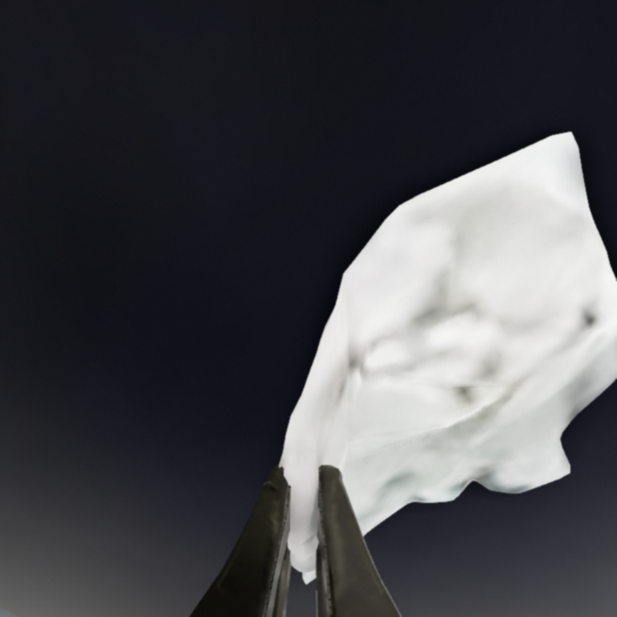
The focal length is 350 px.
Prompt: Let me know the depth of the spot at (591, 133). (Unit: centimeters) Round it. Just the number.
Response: 8

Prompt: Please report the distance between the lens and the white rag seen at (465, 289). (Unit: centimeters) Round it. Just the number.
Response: 10

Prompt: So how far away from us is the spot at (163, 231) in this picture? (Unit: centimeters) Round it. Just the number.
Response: 10

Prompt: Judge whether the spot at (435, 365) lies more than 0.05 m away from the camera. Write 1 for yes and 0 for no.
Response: 1

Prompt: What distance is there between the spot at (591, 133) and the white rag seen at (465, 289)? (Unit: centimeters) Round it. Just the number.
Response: 5

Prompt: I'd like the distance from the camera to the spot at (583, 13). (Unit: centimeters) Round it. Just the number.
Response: 7

